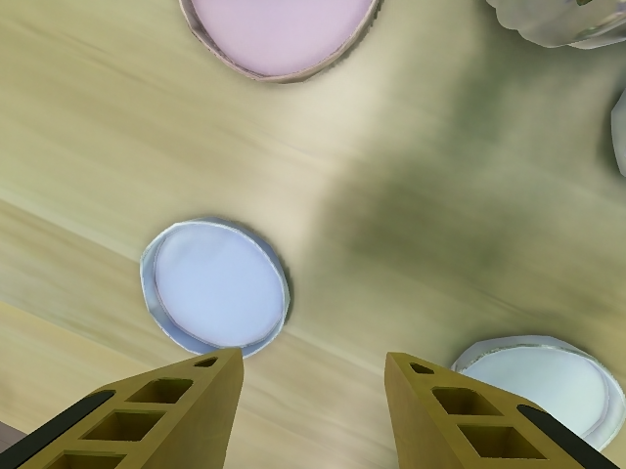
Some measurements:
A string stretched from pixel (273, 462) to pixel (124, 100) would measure 12.9 inches.
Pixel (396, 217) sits 6.9 inches from the camera.
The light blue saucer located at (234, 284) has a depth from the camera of 8.1 inches.
